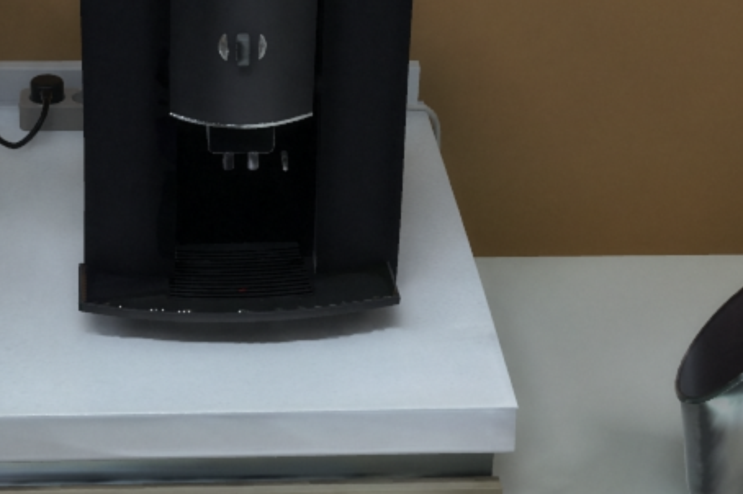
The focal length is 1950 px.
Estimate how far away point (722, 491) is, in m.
1.72
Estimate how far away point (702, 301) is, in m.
2.08
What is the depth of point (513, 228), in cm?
228.5
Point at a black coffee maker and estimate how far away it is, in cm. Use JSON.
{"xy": [228, 92], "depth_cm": 163.7}
